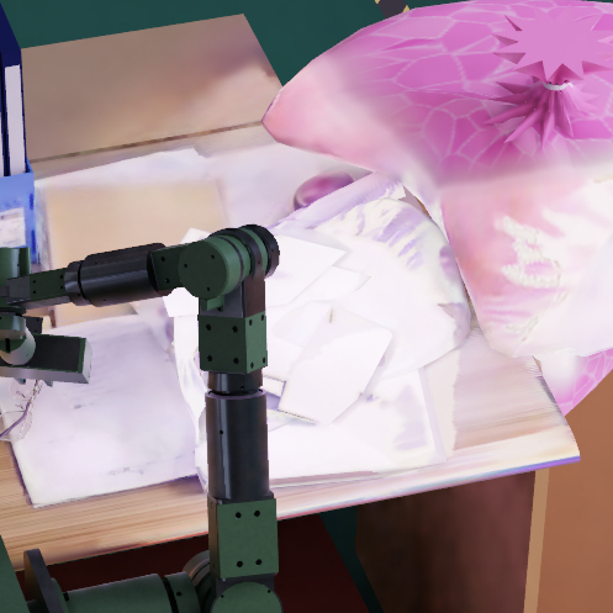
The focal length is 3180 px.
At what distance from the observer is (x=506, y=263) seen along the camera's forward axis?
3.980 m

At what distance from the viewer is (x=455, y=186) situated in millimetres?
4077

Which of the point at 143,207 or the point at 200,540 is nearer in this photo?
the point at 143,207

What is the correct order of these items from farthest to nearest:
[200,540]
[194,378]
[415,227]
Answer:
[200,540], [415,227], [194,378]

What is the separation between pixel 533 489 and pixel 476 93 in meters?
0.538

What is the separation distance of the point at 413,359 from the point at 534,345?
0.155 meters

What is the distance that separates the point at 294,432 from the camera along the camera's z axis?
3806 mm

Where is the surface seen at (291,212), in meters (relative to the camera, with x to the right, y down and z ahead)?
(-0.019, -0.123, 4.168)

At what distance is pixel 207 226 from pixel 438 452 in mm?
534

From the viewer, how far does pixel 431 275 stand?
401.0cm

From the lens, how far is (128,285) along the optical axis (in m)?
3.460

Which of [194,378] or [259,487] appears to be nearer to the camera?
[259,487]

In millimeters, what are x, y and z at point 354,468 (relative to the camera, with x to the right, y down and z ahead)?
(57, 191, 3759)

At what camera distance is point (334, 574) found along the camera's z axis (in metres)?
4.396

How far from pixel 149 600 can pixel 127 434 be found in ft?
1.360

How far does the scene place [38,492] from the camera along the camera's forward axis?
373.1 centimetres

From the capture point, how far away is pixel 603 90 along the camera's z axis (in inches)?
162.05
